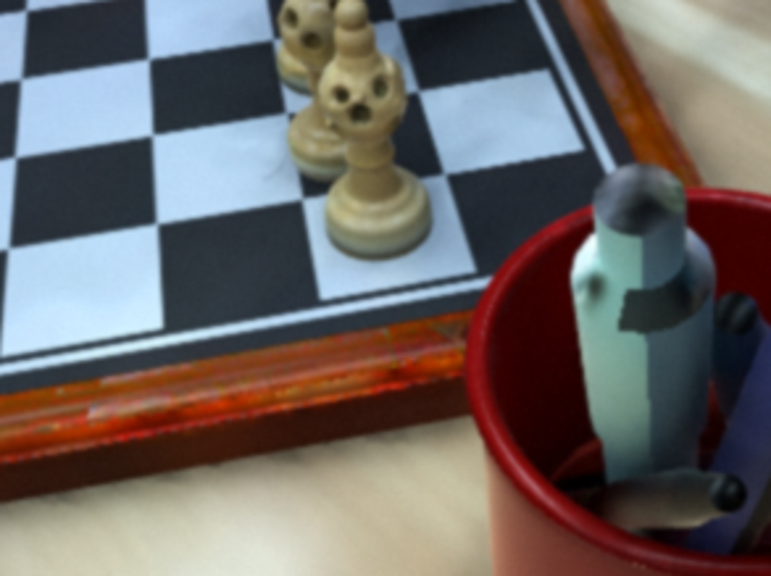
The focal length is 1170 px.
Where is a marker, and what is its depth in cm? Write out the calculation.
Position in the image: (614, 280)
Edges: (578, 329), (712, 311)
Apparent size = sqrt((712 - 578)**2 + (329 - 311)**2) = 135 px
Real size ~ 1.7 cm
Distance from the camera = focal length * real size / apparent size = 1170 * 1.7 / 135 = 14.7 cm
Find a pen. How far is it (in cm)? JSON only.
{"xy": [711, 495], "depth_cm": 12.8}
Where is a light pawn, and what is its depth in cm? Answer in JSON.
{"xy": [361, 203], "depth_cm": 29.6}
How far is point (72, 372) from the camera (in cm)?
28.2
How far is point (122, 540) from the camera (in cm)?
27.4
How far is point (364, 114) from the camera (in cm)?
27.6
